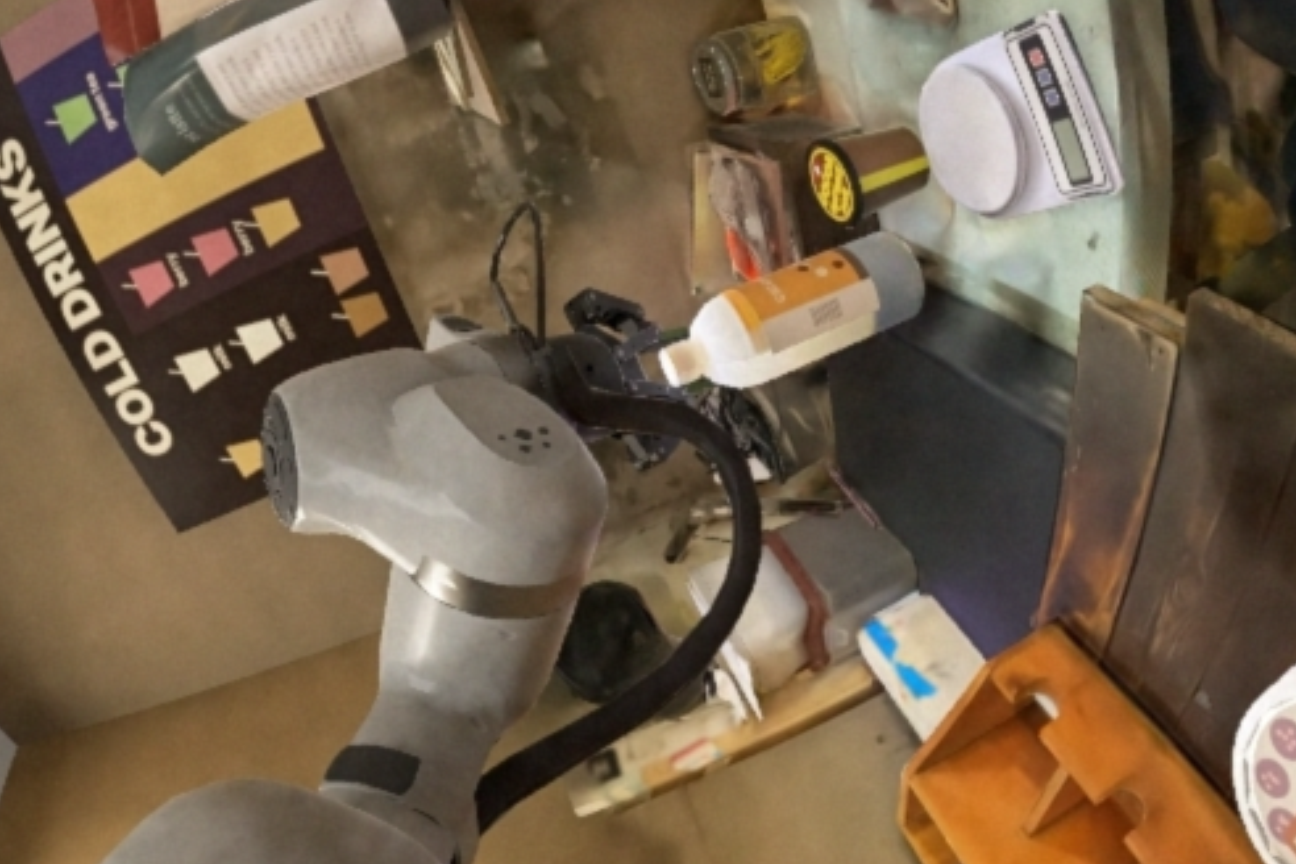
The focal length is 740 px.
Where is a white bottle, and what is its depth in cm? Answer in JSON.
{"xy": [820, 298], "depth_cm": 54.9}
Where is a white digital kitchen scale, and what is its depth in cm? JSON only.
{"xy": [1007, 119], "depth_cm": 49.1}
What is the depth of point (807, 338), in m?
0.552
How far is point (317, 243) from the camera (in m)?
0.887
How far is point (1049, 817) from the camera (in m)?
0.463
